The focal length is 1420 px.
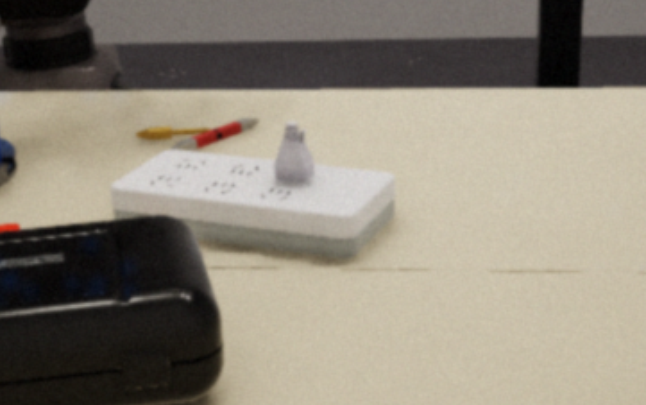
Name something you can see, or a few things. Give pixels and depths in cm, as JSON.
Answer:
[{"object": "white power strip", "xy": [178, 181], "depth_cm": 96.0}, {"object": "black tool case", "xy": [115, 300], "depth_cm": 70.4}]

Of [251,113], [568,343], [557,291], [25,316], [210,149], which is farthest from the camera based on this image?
[251,113]

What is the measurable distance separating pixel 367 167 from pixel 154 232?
12.24 inches

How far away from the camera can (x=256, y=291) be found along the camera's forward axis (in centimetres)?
86.2

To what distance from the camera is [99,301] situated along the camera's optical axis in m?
0.703

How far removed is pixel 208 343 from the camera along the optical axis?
0.711m

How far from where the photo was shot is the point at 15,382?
0.695 metres

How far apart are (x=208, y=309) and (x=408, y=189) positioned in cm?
33.5

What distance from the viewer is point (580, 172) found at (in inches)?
40.80

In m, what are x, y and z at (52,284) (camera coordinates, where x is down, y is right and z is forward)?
(0.042, -0.139, 0.726)

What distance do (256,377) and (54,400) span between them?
114 millimetres

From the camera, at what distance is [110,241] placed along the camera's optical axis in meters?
0.779

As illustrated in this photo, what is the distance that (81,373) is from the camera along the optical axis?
702 millimetres

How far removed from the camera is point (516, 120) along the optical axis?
3.795ft

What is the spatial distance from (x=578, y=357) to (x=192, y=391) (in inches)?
8.26

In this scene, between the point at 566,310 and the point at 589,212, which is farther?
the point at 589,212

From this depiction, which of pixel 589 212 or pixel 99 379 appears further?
pixel 589 212

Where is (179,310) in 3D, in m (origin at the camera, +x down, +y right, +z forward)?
(0.054, -0.071, 0.704)
